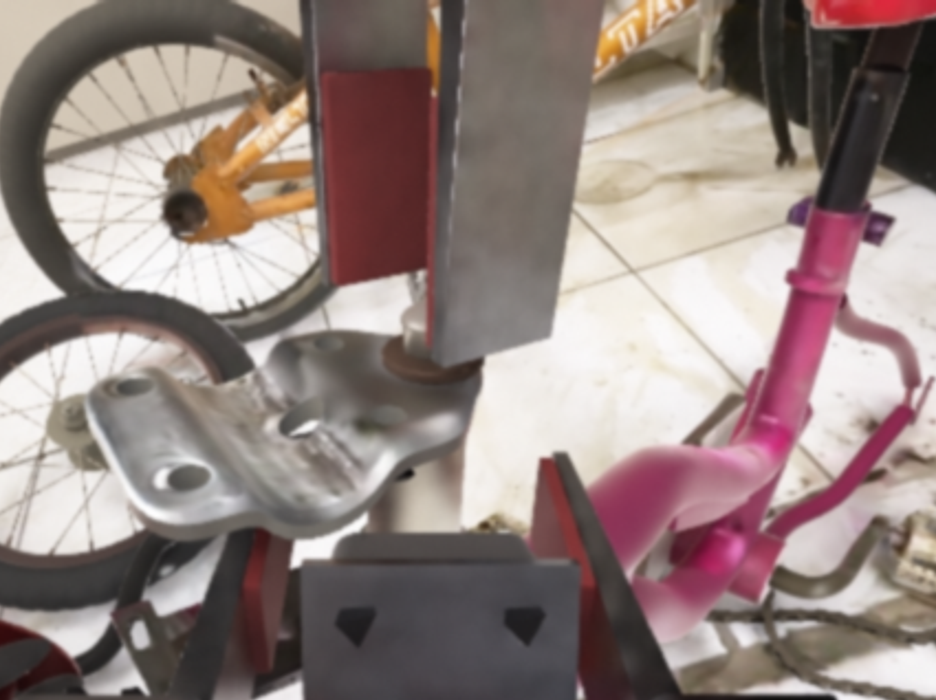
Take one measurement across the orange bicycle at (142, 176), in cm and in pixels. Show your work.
Actual size ≈ 31.1 cm
Edge pixels: (2, 199), (265, 157)
Size in pixels = √((265 - 2)² + (199 - 157)²) = 266 px
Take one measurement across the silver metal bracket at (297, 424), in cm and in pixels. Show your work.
Actual size ≈ 6.7 cm
Edge pixels: (94, 436), (473, 415)
Size in pixels = √((473 - 94)² + (436 - 415)²) = 380 px
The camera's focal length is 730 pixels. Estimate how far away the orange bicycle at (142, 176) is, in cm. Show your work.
Depth = focal length · actual size / size in pixels = 730 · 31.1 / 266 = 85.3 cm
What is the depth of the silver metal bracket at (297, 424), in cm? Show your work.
Depth = focal length · actual size / size in pixels = 730 · 6.7 / 380 = 12.9 cm
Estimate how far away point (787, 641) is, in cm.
55.5
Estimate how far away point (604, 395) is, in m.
0.799
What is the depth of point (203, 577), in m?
0.733
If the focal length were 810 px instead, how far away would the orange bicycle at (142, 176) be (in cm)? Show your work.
Depth = focal length · actual size / size in pixels = 810 · 31.1 / 266 = 94.7 cm
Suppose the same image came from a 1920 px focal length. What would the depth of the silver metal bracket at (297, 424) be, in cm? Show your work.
Depth = focal length · actual size / size in pixels = 1920 · 6.7 / 380 = 33.9 cm
